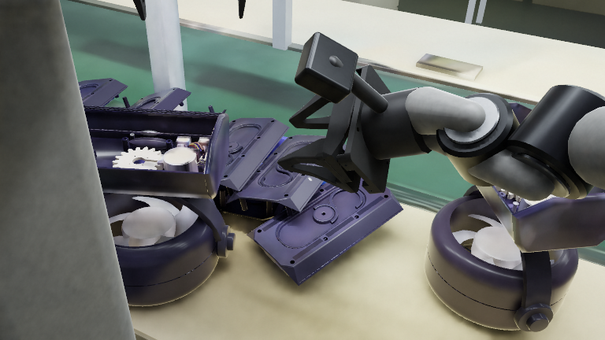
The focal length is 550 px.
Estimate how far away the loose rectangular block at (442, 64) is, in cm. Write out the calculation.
Real size ~ 12.9 cm
Endpoints: (419, 59), (479, 73)
Size in the image = sqrt((479 - 419)**2 + (73 - 59)**2) = 62 px
Depth = focal length * real size / size in the image = 550 * 12.9 / 62 = 114.4 cm
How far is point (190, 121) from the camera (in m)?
0.609
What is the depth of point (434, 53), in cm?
123.4
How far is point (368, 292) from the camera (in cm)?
63.4
